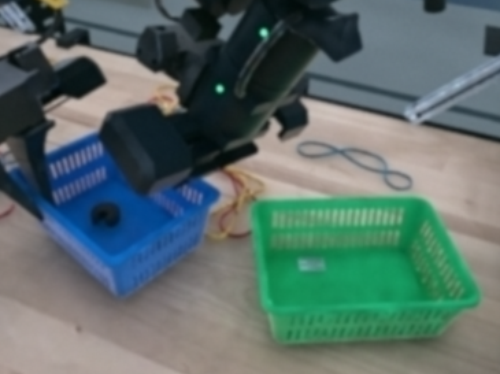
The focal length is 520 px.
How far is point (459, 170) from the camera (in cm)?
58.0
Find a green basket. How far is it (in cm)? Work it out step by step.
Position in the image: (356, 300)
Endpoints: (257, 272), (464, 262)
Size in the image = √((464 − 257)² + (272 − 262)²) = 207 px
True size ≈ 15.6 cm
Depth = focal length × true size / size in the image = 520 × 15.6 / 207 = 39.2 cm
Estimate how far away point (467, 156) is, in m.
0.602
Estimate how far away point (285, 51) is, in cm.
32.6
